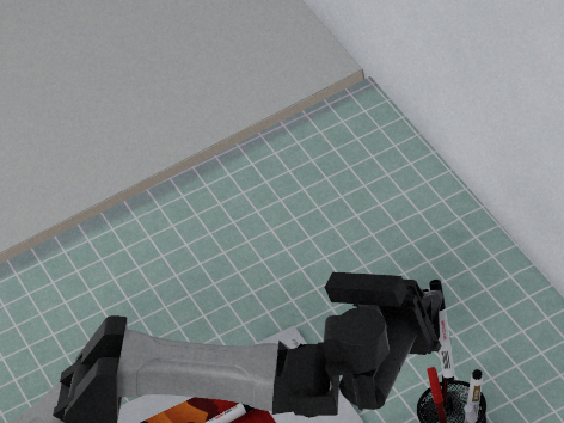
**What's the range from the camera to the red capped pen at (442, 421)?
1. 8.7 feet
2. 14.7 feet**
1

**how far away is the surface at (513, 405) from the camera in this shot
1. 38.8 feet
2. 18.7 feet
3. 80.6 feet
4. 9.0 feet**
4

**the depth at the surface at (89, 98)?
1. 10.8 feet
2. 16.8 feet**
1

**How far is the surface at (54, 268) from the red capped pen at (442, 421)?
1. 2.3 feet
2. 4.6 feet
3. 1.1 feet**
1

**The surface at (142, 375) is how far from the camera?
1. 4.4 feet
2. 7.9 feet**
2

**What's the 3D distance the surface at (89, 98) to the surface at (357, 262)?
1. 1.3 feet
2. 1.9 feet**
2

